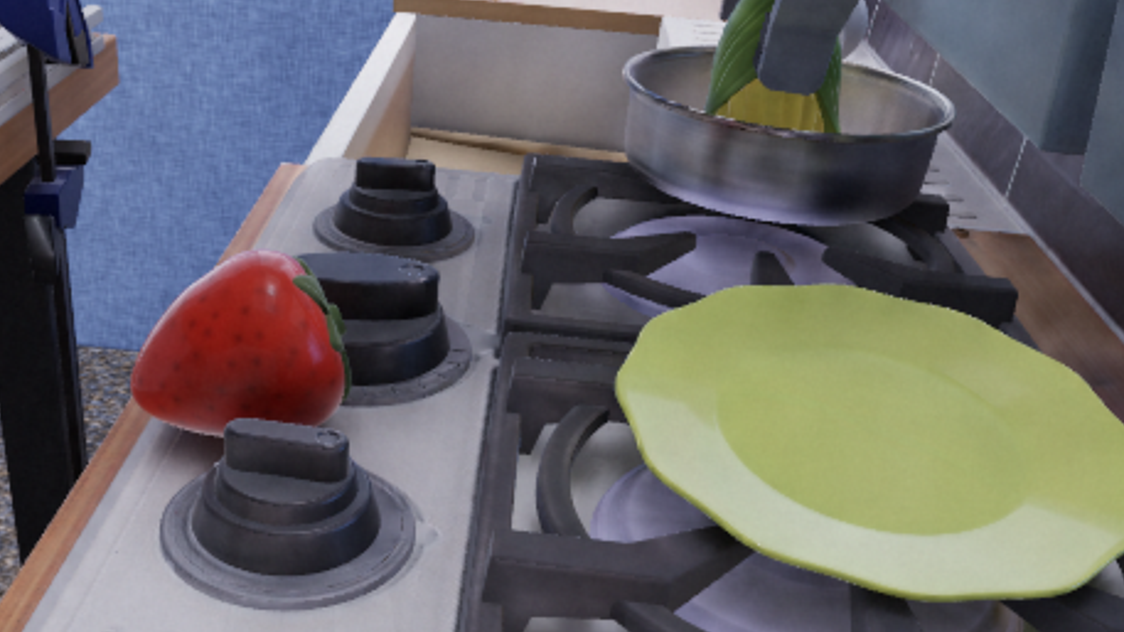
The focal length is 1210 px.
Operator: which is nearer, the yellow-green plate at <972, 441> or the stove knob at <411, 212>
Robot: the yellow-green plate
Operator: distance from camera to the silver pot at <697, 148>?
Robot: 34.0 centimetres
Operator: The stove knob at <411, 212> width?
Robot: 3.1 centimetres
Operator: what is distance between the red strawberry at <215, 375> and the yellow-green plate at <972, 441>
Robot: 14.8 centimetres
Operator: Quick one: depth of the red strawberry at <215, 375>?
Robot: 24.1 centimetres
